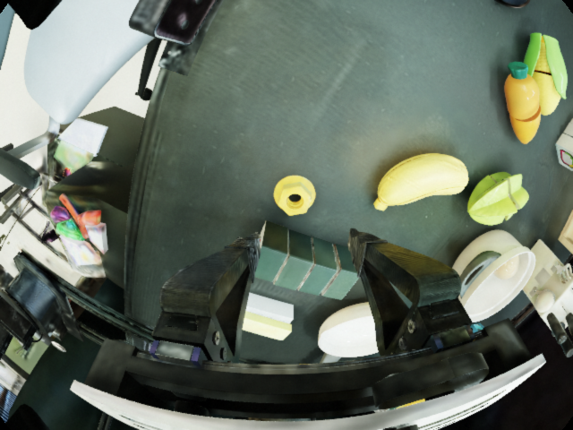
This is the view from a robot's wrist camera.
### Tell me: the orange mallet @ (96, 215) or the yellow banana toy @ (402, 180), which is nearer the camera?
the yellow banana toy

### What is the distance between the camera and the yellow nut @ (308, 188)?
roughly 19.1 cm

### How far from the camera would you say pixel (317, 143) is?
roughly 17.5 cm

